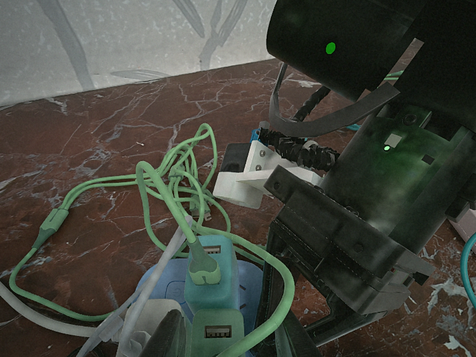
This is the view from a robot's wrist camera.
1. Compute the x-y correction (gripper frame, no approach) needed to point the gripper at the white usb cable @ x=109, y=330. Measure in millimeters. Leave out the unit. Count left and up as positive.
[+77, -74]
2. how much left or right till im lined up with the green charging cable @ x=198, y=255
Measure in millimeters. Leave out the unit. Positive means left.
+13
3. How far to the left or right of where the gripper is pointing is the teal cable @ x=466, y=284? Measure in millimeters. Leave out the unit. Use signs: + is left.
-147
4. The gripper should point straight at the spot at x=262, y=150. How far must it move in each in-plane direction? Measure in millimeters. Leave out the unit. Positive means left and up.
[-26, +24]
5. how much to nudge the hand left or right for the spot at x=464, y=253
Measure in millimeters. Leave out the unit. Use signs: + is left.
-150
6. how far to the white power strip cord @ x=25, y=310 from the fingertips
Measure in millimeters. Leave out the unit.
192
